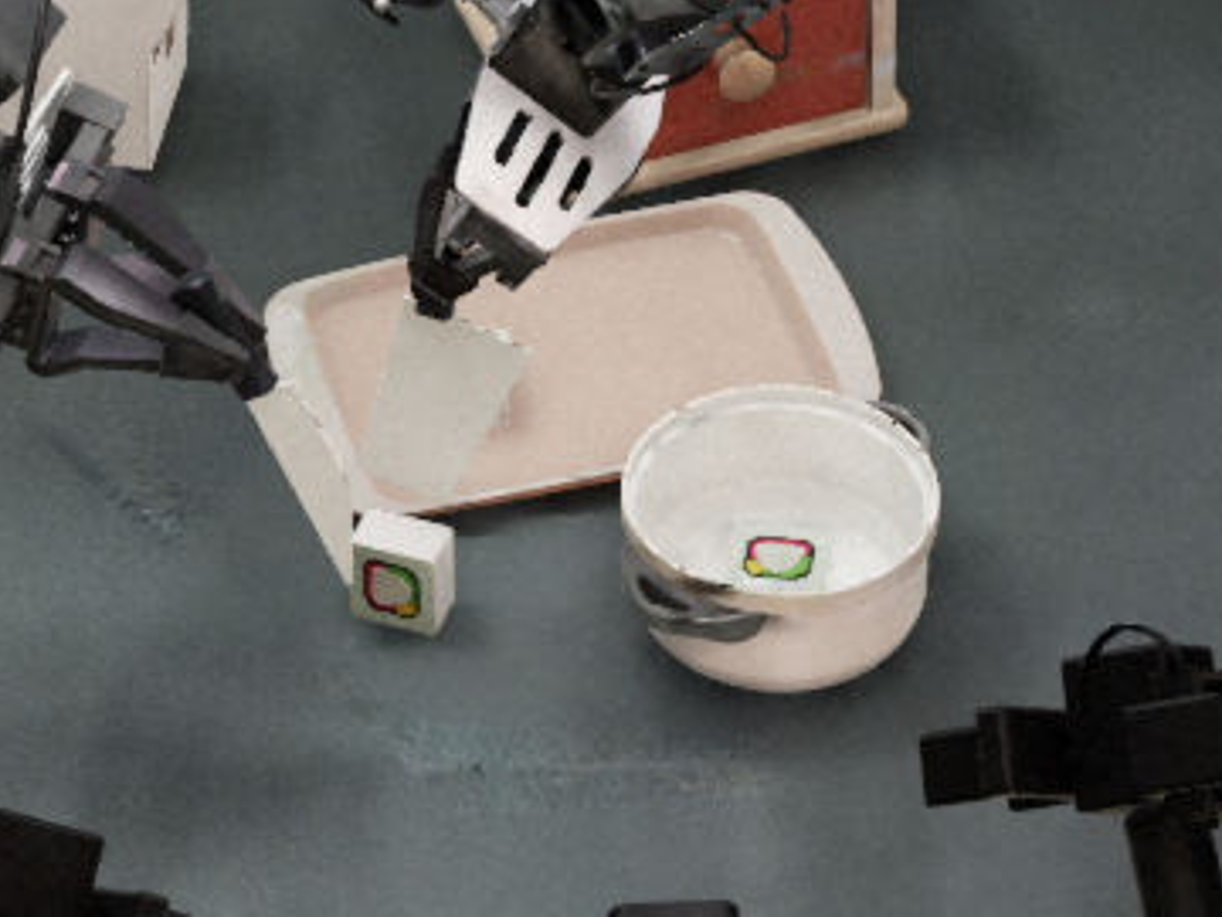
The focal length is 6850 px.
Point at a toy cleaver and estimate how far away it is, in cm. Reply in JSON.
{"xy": [449, 392], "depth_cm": 256.2}
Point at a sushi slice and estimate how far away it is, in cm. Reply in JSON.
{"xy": [392, 585], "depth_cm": 259.3}
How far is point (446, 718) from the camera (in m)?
2.568
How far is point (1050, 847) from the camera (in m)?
2.509
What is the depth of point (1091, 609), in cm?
260.7
